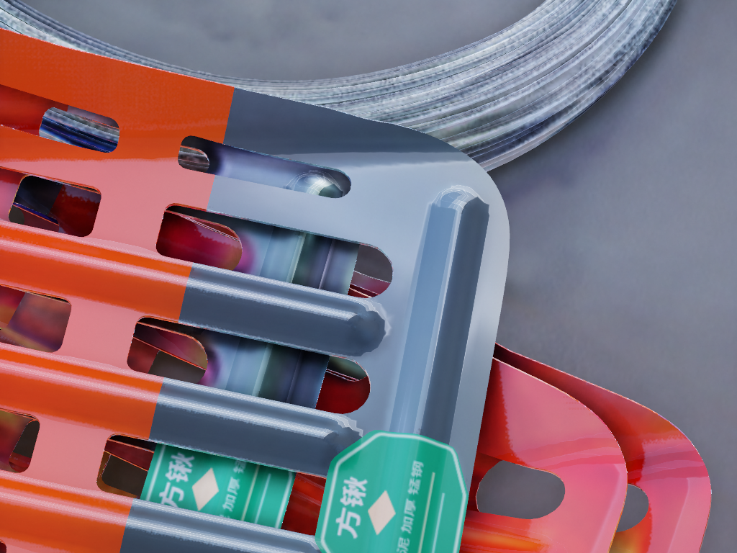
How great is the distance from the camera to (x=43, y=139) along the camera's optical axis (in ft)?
2.973

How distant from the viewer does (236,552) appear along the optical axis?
0.838 m

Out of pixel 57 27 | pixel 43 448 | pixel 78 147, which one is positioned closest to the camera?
pixel 43 448

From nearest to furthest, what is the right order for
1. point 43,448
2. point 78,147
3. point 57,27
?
point 43,448, point 78,147, point 57,27

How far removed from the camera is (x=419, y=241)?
90.8 centimetres

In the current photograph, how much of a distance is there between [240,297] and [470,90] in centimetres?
16.6

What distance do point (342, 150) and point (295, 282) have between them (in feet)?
0.197

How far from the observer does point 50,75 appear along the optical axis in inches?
35.41

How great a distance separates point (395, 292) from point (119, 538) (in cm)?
14.7

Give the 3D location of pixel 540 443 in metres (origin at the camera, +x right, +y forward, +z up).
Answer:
(0.067, 0.894, -0.065)

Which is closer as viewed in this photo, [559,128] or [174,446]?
[174,446]

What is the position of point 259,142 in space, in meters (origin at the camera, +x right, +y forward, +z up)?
(-0.043, 0.918, 0.053)

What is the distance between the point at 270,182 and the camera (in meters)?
0.920

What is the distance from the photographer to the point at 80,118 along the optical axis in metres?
0.960

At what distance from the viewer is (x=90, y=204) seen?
3.039ft

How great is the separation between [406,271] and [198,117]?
4.05 inches

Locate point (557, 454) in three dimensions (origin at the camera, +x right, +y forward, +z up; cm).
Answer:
(7.3, 89.2, -6.9)

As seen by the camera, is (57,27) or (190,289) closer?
(190,289)

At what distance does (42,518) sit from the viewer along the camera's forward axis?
32.94 inches

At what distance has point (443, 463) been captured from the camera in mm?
868

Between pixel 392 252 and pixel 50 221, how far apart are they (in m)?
0.144

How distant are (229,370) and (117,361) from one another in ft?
0.143

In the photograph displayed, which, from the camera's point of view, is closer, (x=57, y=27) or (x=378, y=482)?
(x=378, y=482)
